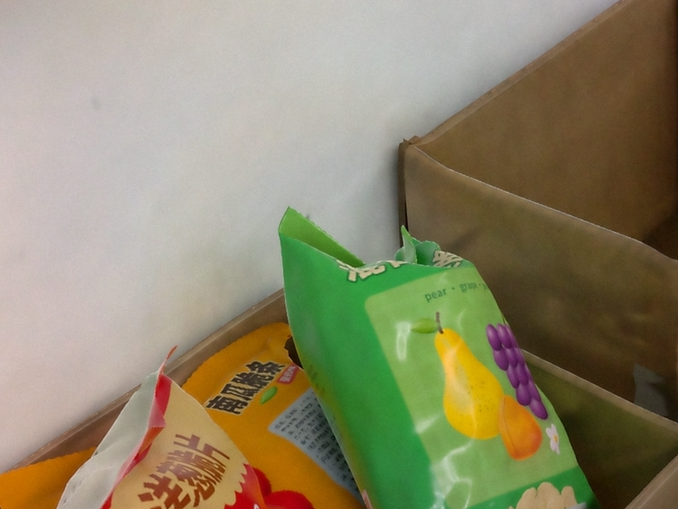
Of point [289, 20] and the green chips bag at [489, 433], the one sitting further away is point [289, 20].
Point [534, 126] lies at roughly 72.9 centimeters from the camera.
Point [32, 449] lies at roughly 55.4 centimeters from the camera.
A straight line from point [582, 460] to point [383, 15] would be 22.5 centimeters long.
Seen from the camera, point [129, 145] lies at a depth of 53.5 centimeters.
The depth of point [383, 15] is 62.5 centimeters.
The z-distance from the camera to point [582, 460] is 57.3 centimeters.
